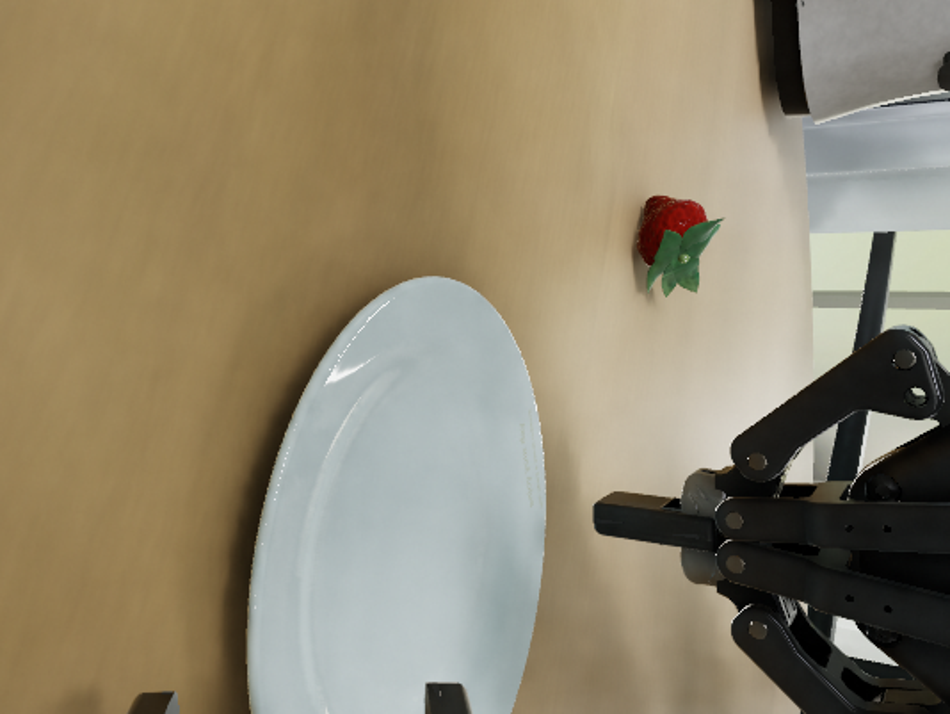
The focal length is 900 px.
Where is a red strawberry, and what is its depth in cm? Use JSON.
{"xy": [687, 228], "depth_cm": 40.4}
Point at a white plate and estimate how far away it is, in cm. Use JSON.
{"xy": [356, 547], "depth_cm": 22.7}
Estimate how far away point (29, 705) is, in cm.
15.3
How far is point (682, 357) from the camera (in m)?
0.490
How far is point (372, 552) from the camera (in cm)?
23.4
